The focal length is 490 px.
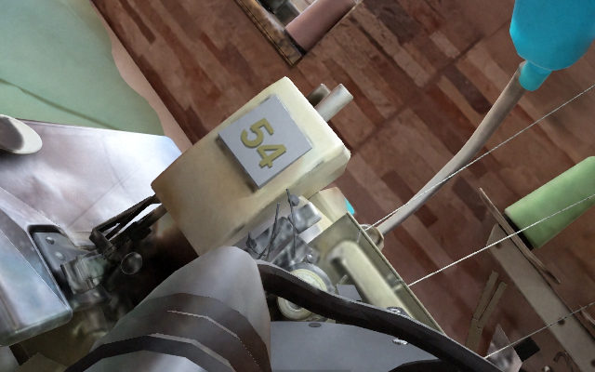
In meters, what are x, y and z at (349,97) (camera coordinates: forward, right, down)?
(0.262, 0.028, -0.048)

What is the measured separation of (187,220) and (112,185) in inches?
4.61

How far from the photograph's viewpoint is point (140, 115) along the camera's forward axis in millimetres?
623

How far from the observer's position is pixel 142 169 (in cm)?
36.0

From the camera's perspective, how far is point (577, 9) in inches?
5.81

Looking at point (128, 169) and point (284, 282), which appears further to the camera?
point (128, 169)

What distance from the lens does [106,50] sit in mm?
682

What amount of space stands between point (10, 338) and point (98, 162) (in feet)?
0.48

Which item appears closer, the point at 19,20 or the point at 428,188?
the point at 428,188

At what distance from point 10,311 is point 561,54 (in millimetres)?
242

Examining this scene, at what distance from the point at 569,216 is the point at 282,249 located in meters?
0.36

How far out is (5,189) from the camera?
9.83 inches

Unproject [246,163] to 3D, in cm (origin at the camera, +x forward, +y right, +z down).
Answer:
(21.6, -2.2, -1.0)

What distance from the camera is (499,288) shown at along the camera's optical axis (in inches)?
19.20

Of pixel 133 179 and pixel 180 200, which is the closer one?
pixel 180 200

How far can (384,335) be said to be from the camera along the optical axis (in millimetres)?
131

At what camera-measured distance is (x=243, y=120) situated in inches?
8.68
